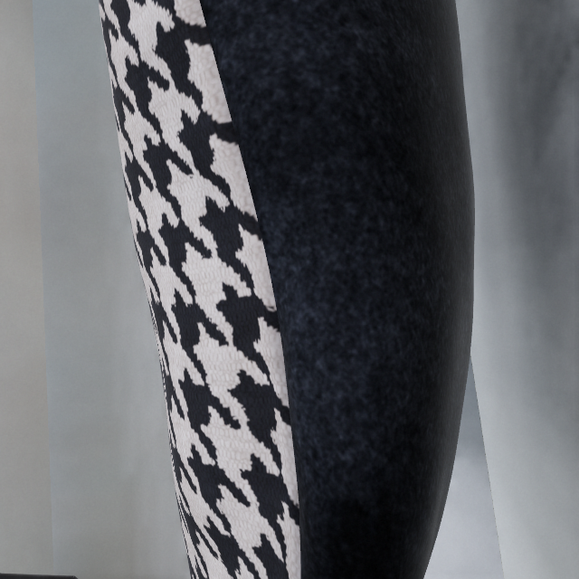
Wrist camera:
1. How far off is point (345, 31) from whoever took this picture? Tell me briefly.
Looks like 10.8cm.
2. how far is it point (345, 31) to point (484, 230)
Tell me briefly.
Around 35.6cm, point to point.
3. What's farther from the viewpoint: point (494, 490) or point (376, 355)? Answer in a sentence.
It's point (494, 490).
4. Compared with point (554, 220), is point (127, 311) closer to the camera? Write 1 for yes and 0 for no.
0
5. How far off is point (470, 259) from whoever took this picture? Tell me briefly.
Maybe 15.4cm.
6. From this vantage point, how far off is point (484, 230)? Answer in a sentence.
Its depth is about 43.7cm.
